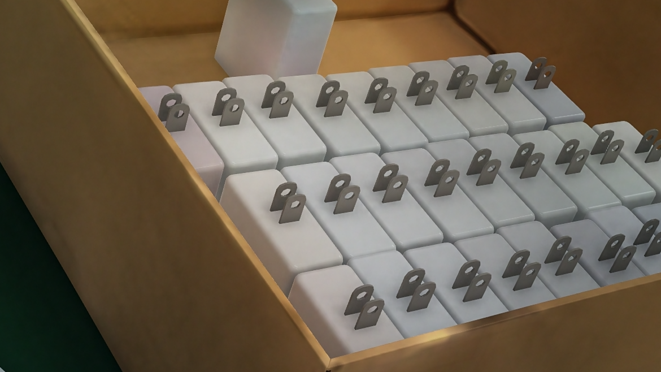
<question>Tell me which of the spot at (x=482, y=332) and the spot at (x=449, y=1) is more distant from the lens.</question>
<answer>The spot at (x=449, y=1)</answer>
<question>Range to the spot at (x=462, y=252)?</question>
<answer>17.7 in</answer>
<question>Judging from the image, how far is the spot at (x=482, y=332) from the spot at (x=466, y=254)?</question>
<answer>2.9 in</answer>
<question>Distance of the spot at (x=466, y=254) from camera < 7 in?</question>
<answer>No</answer>
<question>Need depth of the spot at (x=38, y=3) from the camera.</question>
<answer>18.4 in</answer>
<question>The spot at (x=572, y=345) is less than 36 in from camera, true?</question>
<answer>Yes</answer>
<question>How far apart are the spot at (x=536, y=230) and the spot at (x=462, y=252) in real space, point to point?</question>
<answer>1.5 in</answer>
